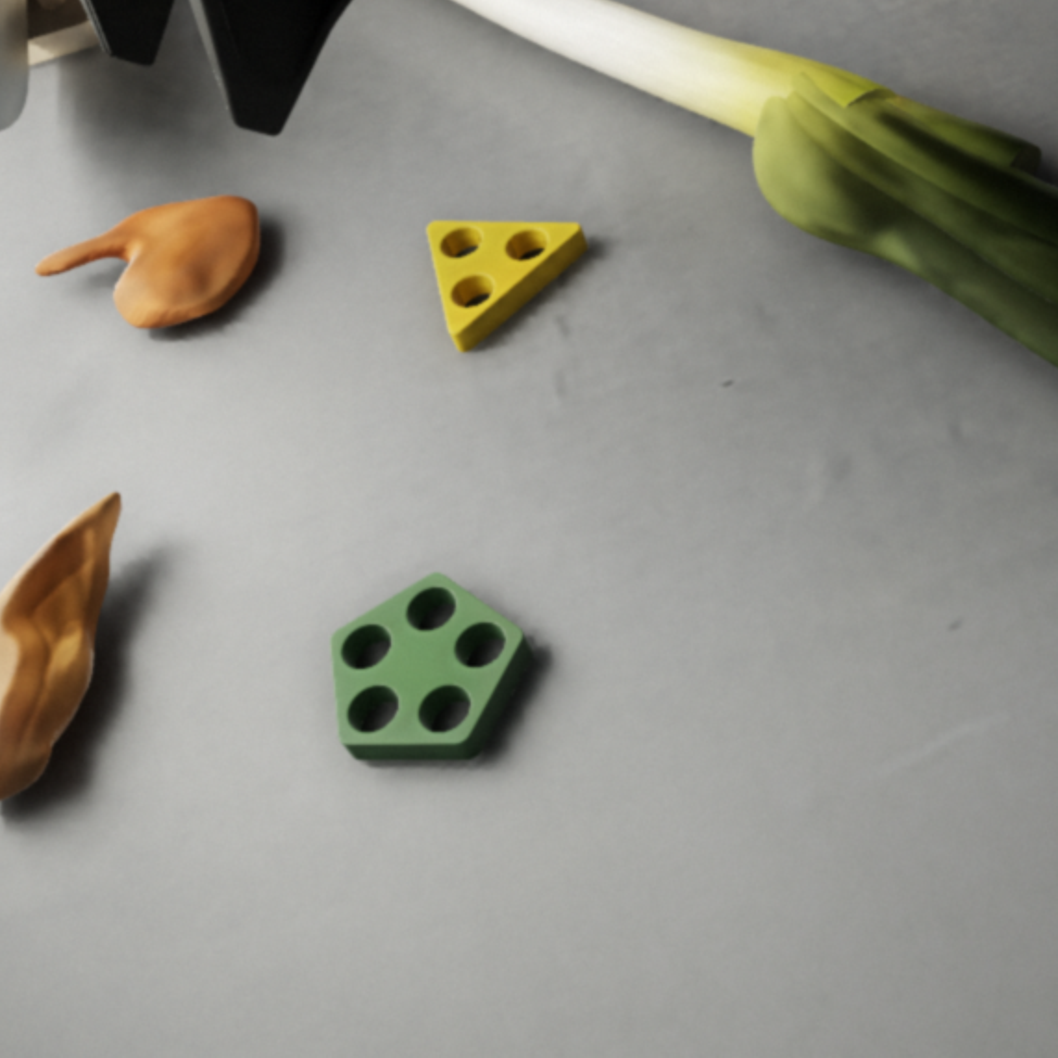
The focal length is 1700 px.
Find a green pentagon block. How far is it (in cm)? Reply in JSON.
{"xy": [408, 664], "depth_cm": 41.6}
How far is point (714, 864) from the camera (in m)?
0.38
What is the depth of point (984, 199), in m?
0.45
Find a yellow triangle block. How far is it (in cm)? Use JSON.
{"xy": [475, 325], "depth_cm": 48.5}
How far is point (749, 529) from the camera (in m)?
0.43
